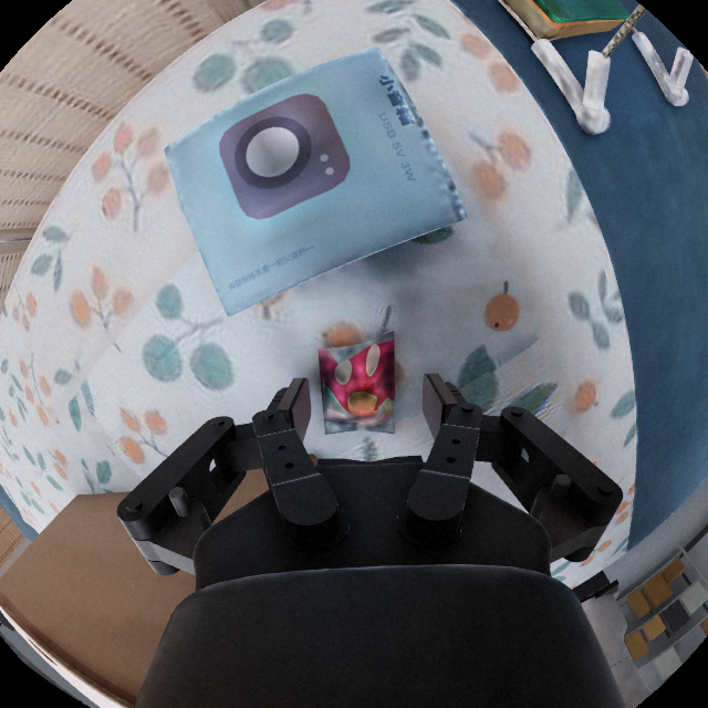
lens-to-pixel x=173, y=292 distance (mm) = 167
range to the metal wire stand located at x=597, y=122 (mm) = 108
depth order the small blue box located at x=295, y=212 vs the small candy packet located at x=353, y=391 - farther = small candy packet
pixel x=94, y=384 depth from viewpoint (mm) = 189
camera-to-pixel x=382, y=355 distance (mm) = 170
pixel x=441, y=65 depth (mm) = 121
camera-to-pixel x=273, y=93 distance (mm) = 76
closer one (pixel x=624, y=550, pixel x=418, y=431) = pixel x=418, y=431
